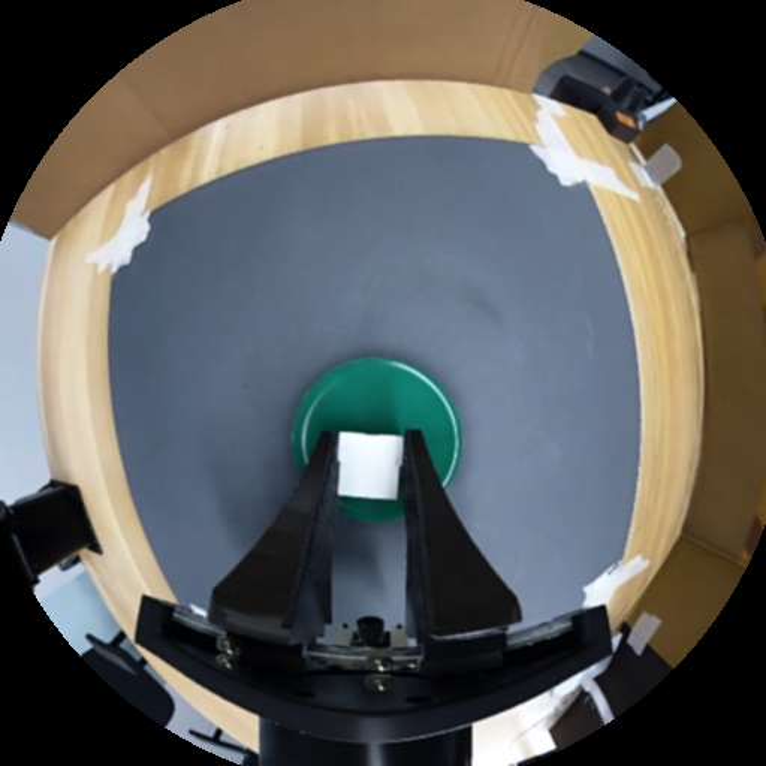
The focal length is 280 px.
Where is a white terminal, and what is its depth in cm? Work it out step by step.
Position in the image: (368, 454)
Opposite edges: (340, 463), (399, 468)
Span in the image = √((399 − 340)² + (468 − 463)²) = 59 px
Real span ≈ 2.2 cm
Distance from the camera = focal length × real span ÷ span in the image = 280 × 2.2 ÷ 59 = 10.4 cm
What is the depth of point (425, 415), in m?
0.139
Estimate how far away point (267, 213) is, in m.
0.143
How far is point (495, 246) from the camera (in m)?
0.144
